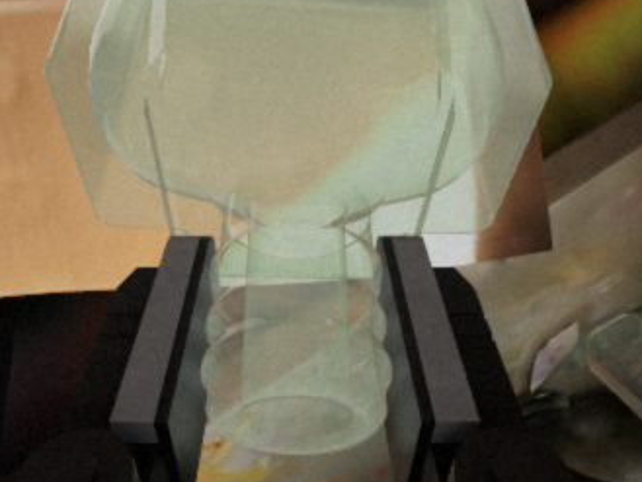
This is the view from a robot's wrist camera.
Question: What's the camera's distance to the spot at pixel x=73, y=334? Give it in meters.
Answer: Along the camera's viewing axis, the spot at pixel x=73, y=334 is 1.073 m out.

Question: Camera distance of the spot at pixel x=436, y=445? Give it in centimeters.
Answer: The spot at pixel x=436, y=445 is at a depth of 6.7 cm.

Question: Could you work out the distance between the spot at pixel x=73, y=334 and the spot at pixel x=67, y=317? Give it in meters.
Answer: From the spot at pixel x=73, y=334 to the spot at pixel x=67, y=317 it is 0.042 m.

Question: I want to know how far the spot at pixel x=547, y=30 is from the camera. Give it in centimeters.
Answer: From where the picture was taken, the spot at pixel x=547, y=30 is about 109.6 cm away.

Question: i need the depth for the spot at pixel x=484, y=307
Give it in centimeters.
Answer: Along the camera's viewing axis, the spot at pixel x=484, y=307 is 52.3 cm out.

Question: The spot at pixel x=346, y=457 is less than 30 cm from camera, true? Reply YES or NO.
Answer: NO

